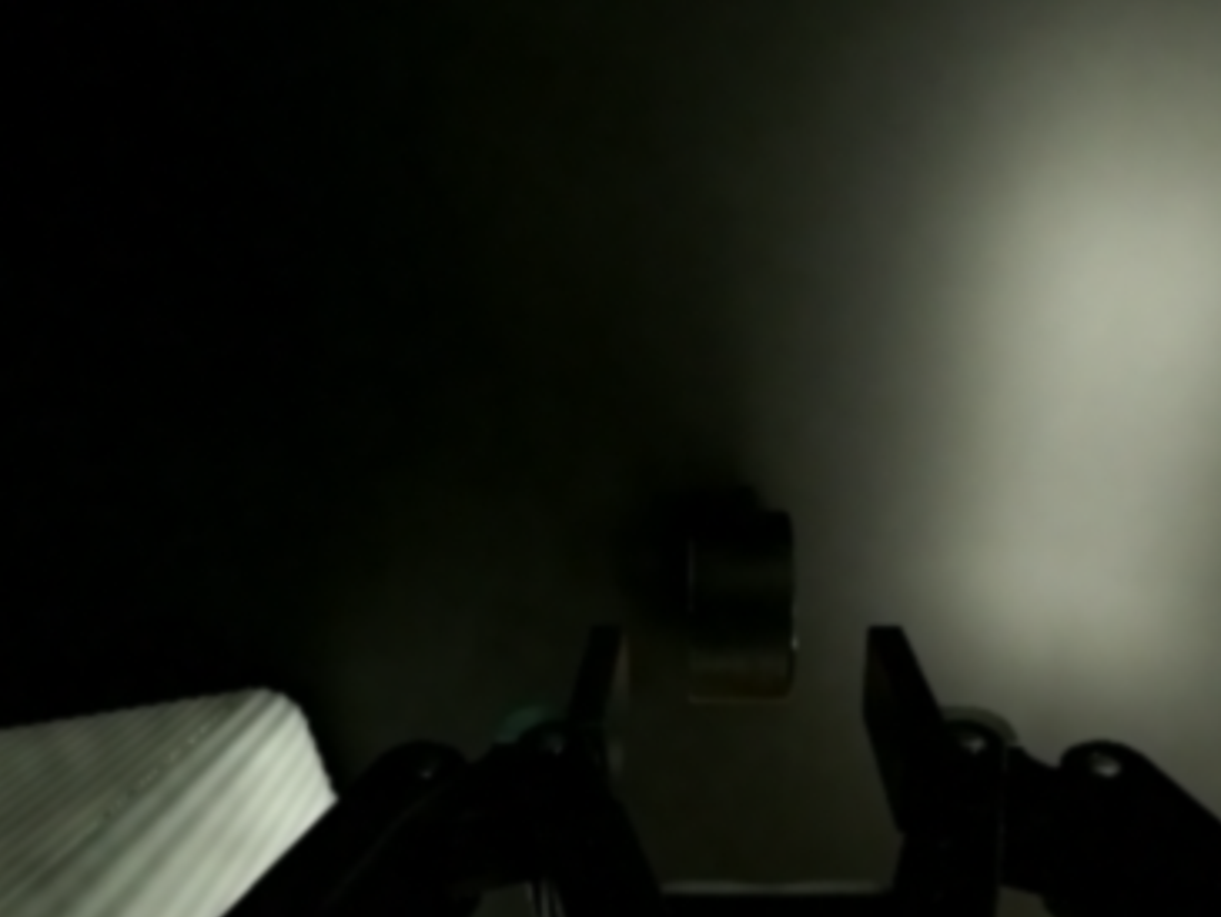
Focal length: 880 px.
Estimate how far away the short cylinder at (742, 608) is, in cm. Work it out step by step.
Physical size: about 4.5 cm
Endpoints: (742, 512), (742, 702)
Apparent size = 702 - 512 = 190 px
Depth = focal length * physical size / apparent size = 880 * 4.5 / 190 = 20.8 cm
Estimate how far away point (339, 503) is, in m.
0.239
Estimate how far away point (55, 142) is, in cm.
20.9
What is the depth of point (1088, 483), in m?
0.237
